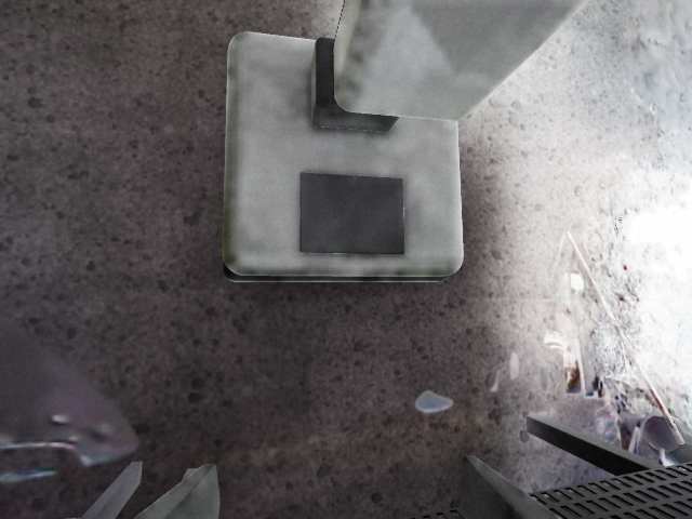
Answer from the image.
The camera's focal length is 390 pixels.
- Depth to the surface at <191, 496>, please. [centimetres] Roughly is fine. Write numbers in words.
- eight centimetres
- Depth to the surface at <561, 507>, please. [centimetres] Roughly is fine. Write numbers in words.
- fifty-two centimetres
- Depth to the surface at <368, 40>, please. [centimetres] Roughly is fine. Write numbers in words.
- thirty-three centimetres
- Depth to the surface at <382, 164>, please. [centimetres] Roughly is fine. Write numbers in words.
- seventy-five centimetres
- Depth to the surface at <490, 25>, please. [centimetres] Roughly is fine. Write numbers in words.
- thirty-one centimetres
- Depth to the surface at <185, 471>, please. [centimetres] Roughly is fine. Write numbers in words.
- eighty centimetres
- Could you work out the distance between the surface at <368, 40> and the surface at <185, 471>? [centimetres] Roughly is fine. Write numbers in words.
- eighty-six centimetres
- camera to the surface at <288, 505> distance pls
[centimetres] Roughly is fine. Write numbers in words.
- eighty-three centimetres
